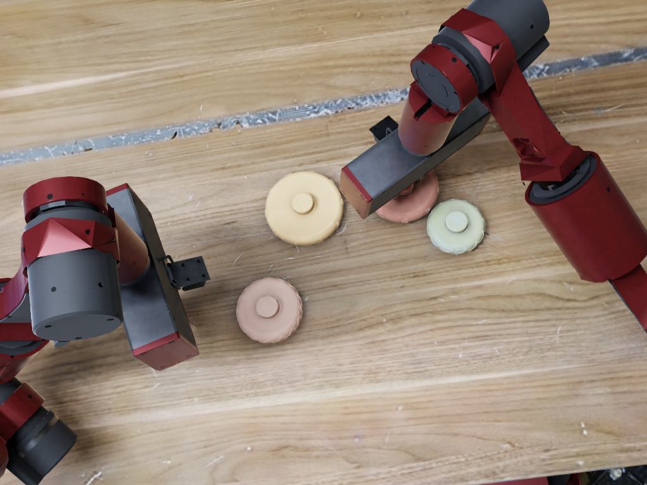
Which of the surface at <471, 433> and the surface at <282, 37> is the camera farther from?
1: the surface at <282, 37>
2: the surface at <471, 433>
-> 1
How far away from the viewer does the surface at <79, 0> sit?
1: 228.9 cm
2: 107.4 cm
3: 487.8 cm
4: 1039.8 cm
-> 2
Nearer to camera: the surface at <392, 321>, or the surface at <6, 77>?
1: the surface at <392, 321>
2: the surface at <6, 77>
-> 1
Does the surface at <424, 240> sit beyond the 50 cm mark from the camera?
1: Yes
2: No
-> 1
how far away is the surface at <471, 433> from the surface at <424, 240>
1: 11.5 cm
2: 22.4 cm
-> 2
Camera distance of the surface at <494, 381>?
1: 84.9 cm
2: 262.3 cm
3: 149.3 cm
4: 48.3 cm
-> 1
